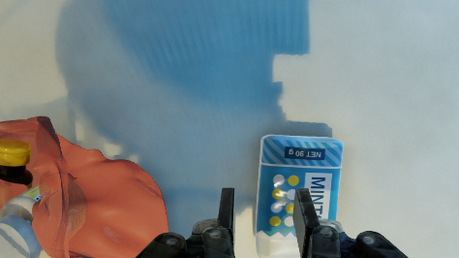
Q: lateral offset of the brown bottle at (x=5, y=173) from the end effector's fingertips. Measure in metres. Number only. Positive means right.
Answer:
-0.213
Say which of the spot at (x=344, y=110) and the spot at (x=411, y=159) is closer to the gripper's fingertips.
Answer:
spot at (x=344, y=110)
